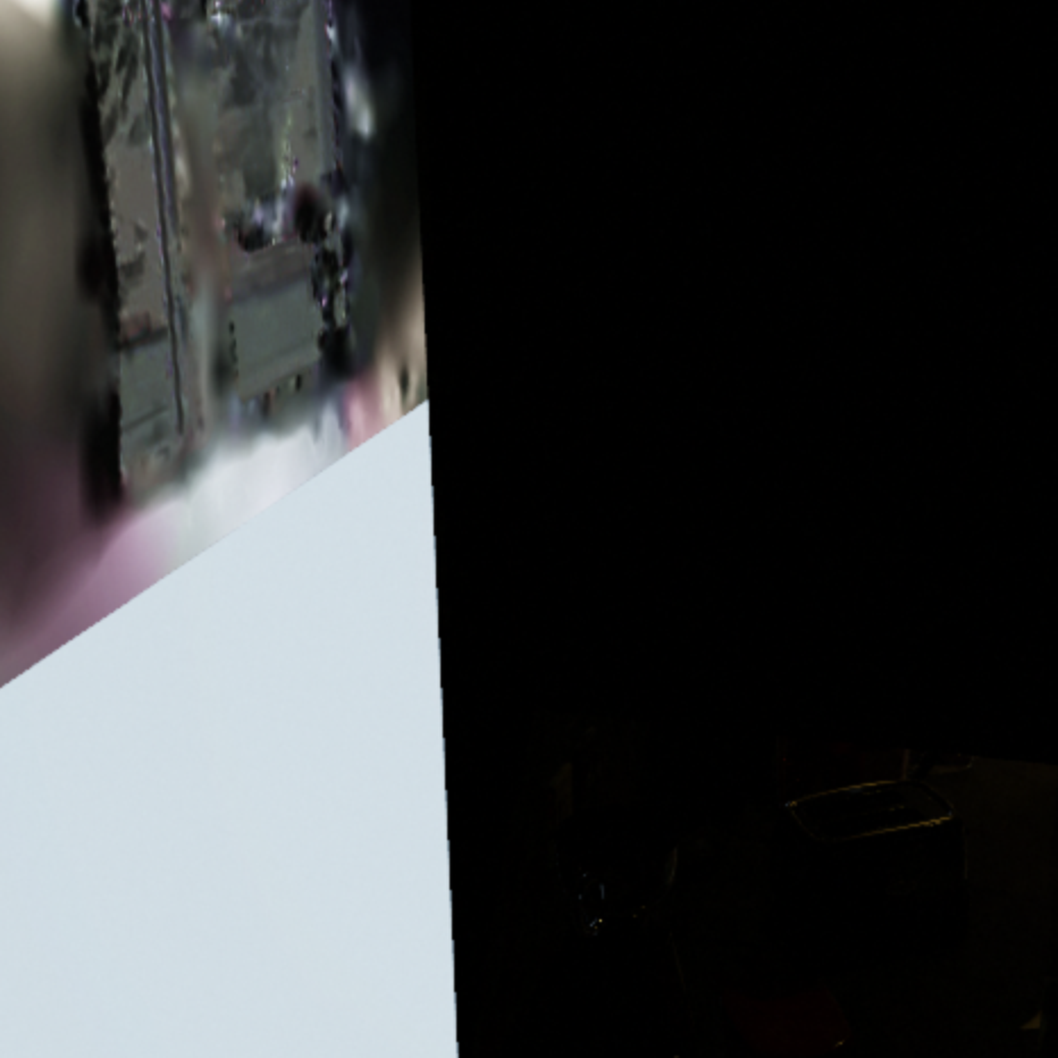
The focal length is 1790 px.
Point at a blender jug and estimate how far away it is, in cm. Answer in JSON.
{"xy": [614, 843], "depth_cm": 200.8}
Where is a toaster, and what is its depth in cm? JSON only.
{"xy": [827, 893], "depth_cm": 224.6}
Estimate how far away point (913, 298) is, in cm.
161.4
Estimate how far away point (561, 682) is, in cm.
183.0
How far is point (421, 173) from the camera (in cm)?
166.8
